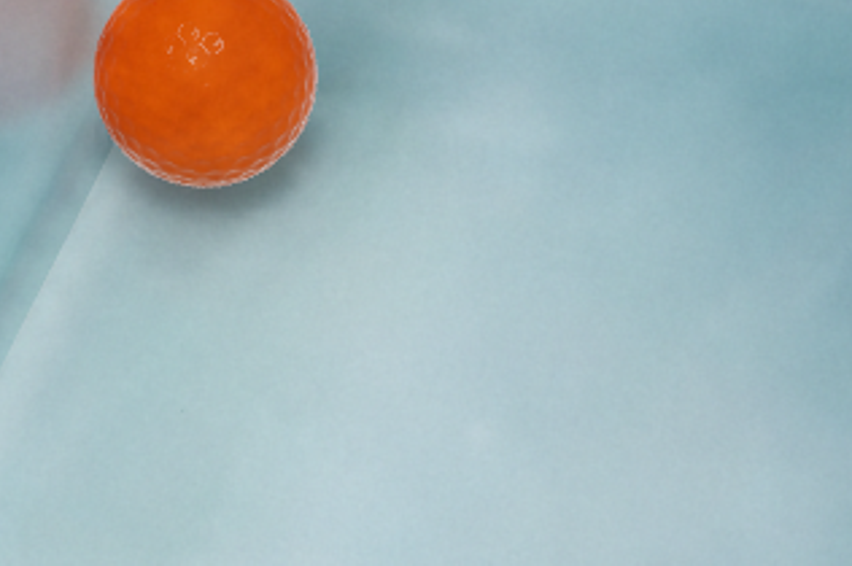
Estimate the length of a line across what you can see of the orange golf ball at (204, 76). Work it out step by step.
True size ≈ 4.2 cm
Edge pixels: (95, 76), (317, 76)
Apparent size = 317 - 95 = 222 px
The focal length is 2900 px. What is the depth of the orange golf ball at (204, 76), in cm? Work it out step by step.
Distance = focal length * true size / apparent size = 2900 * 4.2 / 222 = 54.9 cm
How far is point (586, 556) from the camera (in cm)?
52.4
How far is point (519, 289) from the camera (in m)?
0.56
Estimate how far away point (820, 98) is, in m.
0.59
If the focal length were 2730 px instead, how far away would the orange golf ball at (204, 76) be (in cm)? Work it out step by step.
Distance = focal length * true size / apparent size = 2730 * 4.2 / 222 = 51.6 cm
